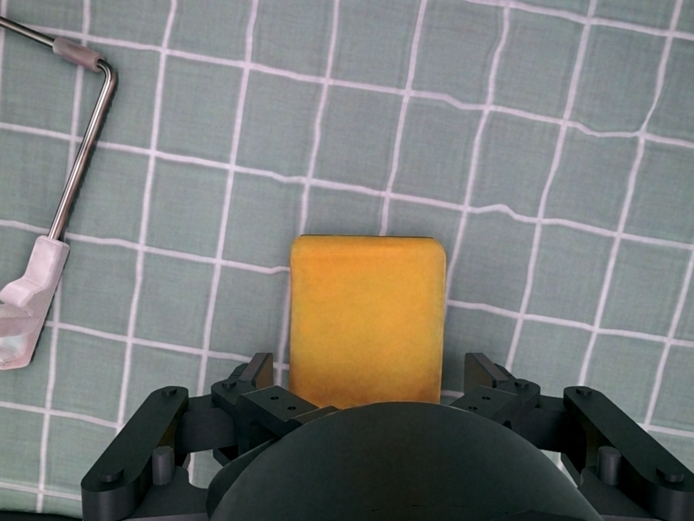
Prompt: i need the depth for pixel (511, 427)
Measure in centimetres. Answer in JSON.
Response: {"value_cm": 13.0}

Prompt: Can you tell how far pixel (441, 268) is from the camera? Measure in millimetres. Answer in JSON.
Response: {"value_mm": 191}

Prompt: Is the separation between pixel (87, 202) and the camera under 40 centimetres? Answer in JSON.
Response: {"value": true}

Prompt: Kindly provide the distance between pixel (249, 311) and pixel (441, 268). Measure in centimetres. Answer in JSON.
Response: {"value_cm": 9.9}

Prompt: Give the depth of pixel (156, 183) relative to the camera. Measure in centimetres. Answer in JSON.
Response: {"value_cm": 21.7}

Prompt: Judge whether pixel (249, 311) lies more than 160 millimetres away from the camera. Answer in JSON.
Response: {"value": true}

